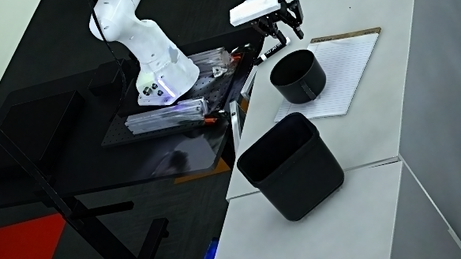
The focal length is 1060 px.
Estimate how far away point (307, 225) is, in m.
2.365
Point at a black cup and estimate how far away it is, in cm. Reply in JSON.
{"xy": [303, 83], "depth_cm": 260.0}
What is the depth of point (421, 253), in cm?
229.1
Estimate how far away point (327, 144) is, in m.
2.522
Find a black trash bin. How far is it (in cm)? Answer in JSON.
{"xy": [270, 167], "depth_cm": 242.8}
